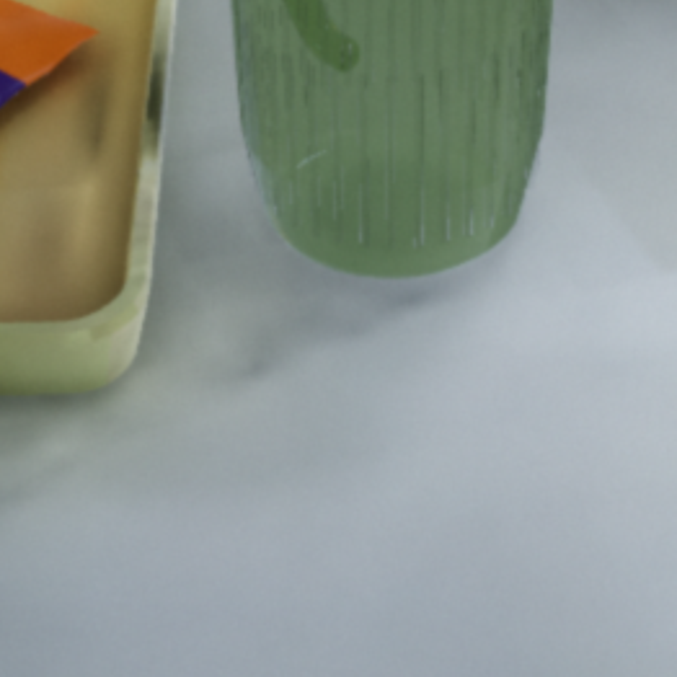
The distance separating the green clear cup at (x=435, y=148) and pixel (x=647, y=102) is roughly 11.5 centimeters.
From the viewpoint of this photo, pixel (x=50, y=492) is 38.0 centimeters away.
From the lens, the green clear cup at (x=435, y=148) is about 39.8 centimeters away.
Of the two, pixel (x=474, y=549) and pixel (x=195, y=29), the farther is pixel (x=195, y=29).
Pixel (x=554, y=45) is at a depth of 51.3 centimeters.
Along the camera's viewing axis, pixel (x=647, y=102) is 48.9 centimeters out.
